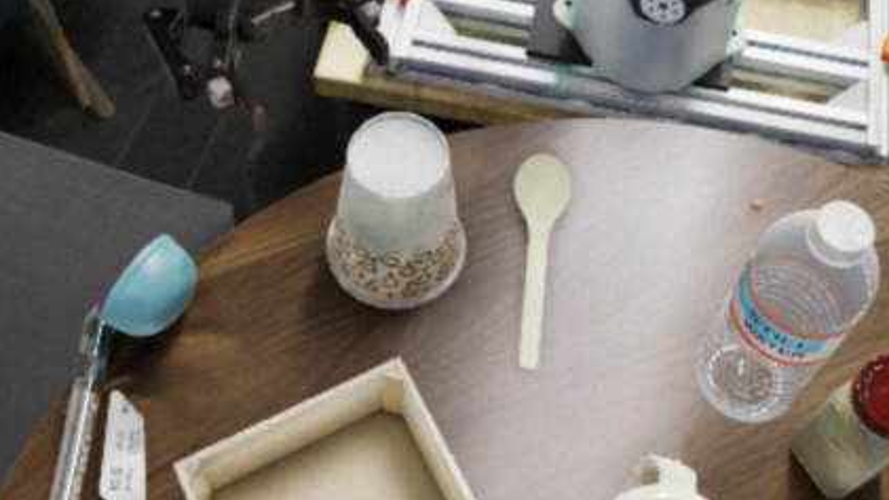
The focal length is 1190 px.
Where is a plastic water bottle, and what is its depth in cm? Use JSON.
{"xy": [780, 334], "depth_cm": 61.1}
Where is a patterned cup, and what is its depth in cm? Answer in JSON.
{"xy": [387, 220], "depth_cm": 67.2}
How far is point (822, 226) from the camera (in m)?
0.57
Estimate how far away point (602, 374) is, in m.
0.73
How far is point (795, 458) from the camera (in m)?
0.71
